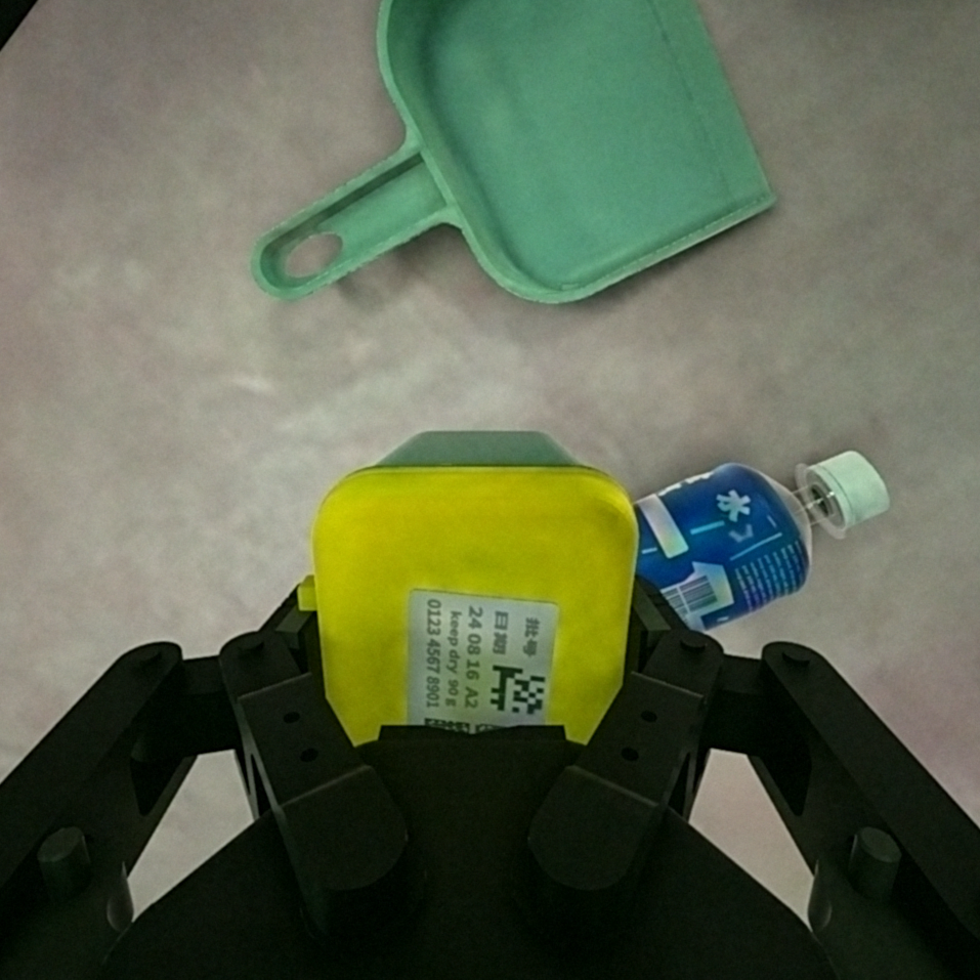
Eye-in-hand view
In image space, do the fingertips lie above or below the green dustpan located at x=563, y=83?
below
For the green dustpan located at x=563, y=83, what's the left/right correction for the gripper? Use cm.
3.5 cm to the right
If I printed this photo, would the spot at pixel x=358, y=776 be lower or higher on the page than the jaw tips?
lower
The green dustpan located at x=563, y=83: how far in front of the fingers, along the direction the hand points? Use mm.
approx. 130 mm
